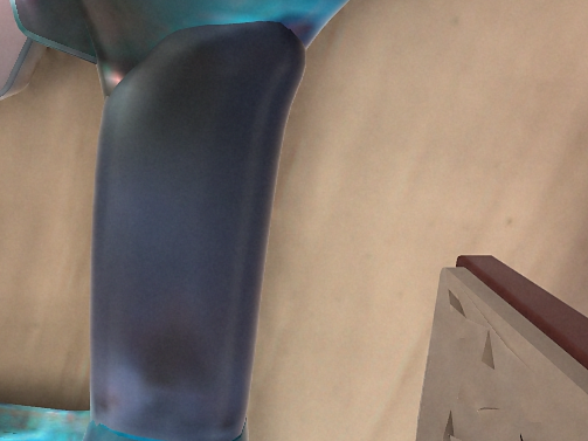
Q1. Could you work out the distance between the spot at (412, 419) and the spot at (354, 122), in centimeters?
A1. 8

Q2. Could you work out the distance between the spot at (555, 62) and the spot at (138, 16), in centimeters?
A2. 10

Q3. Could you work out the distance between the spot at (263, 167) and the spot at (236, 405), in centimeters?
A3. 5

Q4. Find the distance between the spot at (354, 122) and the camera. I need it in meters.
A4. 0.17

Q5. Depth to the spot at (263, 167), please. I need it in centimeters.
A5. 13

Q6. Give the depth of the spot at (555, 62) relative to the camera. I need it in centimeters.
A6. 17

